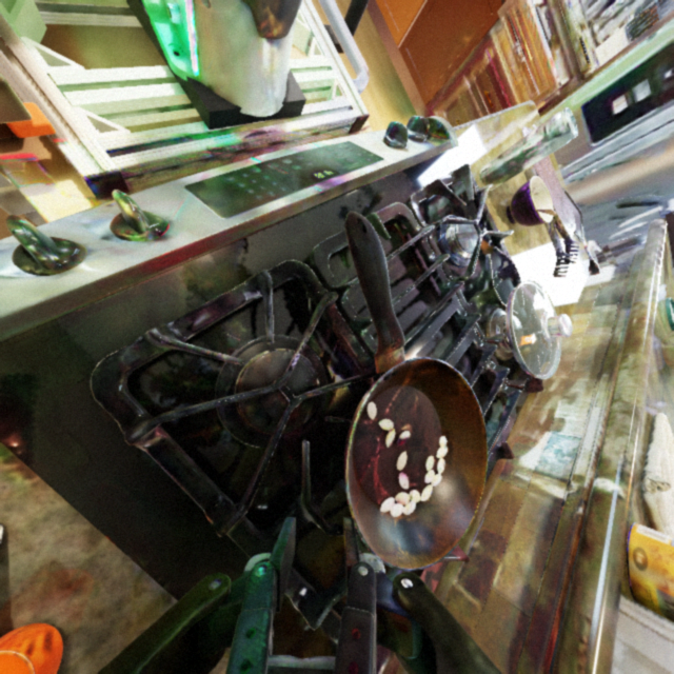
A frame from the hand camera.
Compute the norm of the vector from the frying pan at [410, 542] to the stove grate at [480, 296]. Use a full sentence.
The distance from the frying pan at [410, 542] to the stove grate at [480, 296] is 39.8 cm.

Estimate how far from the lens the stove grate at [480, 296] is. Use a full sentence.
Judging by eye, the stove grate at [480, 296] is 43.5 cm from the camera.

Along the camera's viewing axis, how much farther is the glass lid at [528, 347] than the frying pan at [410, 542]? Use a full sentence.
Taking the frying pan at [410, 542] as the reference, the glass lid at [528, 347] is farther away by 17.1 cm.

